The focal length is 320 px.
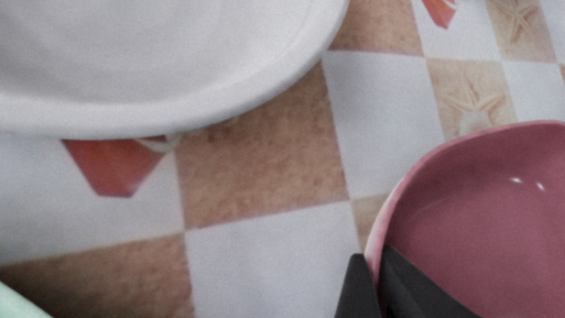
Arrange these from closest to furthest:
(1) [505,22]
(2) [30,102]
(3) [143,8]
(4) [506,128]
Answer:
(2) [30,102], (4) [506,128], (3) [143,8], (1) [505,22]

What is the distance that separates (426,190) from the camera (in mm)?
109

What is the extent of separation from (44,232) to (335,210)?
0.301ft

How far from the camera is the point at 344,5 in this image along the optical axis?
91 millimetres

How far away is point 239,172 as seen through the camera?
12.1 cm

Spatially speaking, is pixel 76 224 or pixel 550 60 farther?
pixel 550 60

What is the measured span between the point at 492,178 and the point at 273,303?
0.102 metres

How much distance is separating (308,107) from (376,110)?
34mm

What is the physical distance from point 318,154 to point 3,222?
0.097 metres

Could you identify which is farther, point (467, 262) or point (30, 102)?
point (467, 262)

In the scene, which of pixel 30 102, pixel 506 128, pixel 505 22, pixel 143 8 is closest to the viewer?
pixel 30 102

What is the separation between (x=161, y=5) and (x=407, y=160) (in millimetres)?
118

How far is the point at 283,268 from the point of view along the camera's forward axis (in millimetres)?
117

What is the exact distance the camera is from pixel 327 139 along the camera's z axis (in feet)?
0.434

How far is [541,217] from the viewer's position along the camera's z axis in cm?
13.0

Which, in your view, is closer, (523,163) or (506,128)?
(506,128)

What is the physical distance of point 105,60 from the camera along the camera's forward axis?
0.368 ft

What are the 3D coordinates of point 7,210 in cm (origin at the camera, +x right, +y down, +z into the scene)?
(-7.3, 1.4, 9.9)

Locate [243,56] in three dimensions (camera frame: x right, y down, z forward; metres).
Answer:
(-0.012, -0.036, 0.117)

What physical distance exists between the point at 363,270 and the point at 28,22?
0.120m

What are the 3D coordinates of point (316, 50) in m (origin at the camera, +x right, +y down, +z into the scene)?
(0.010, -0.028, 0.085)

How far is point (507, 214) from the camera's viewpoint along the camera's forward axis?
0.123 meters

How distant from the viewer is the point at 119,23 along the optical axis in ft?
0.384
